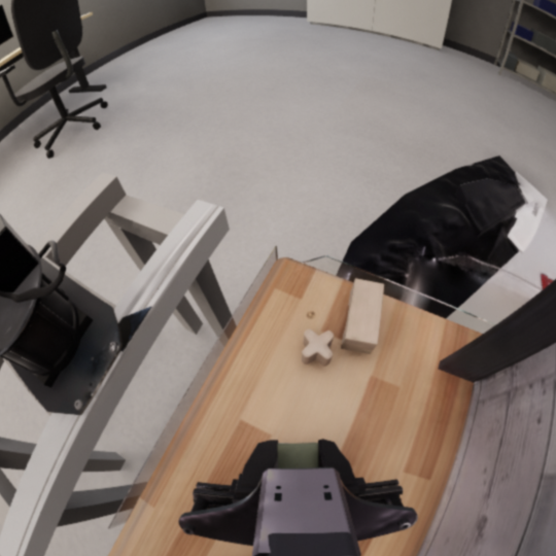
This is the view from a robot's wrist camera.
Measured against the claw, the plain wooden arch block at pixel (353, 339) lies right.
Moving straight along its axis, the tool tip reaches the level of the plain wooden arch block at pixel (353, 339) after 8.5 cm.
